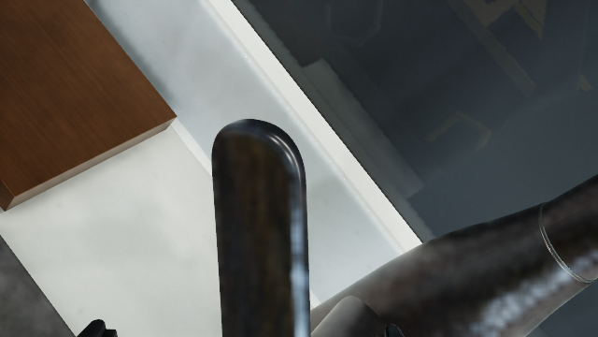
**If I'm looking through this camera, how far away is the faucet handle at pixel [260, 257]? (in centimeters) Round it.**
Approximately 13 cm.

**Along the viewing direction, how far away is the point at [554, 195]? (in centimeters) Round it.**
Approximately 24 cm.

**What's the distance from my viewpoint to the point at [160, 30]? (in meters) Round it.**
Approximately 0.29 m.

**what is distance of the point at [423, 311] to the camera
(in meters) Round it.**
Approximately 0.19 m.

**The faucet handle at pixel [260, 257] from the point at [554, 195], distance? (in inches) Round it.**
Approximately 6 in.

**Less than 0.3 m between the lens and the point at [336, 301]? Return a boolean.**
True

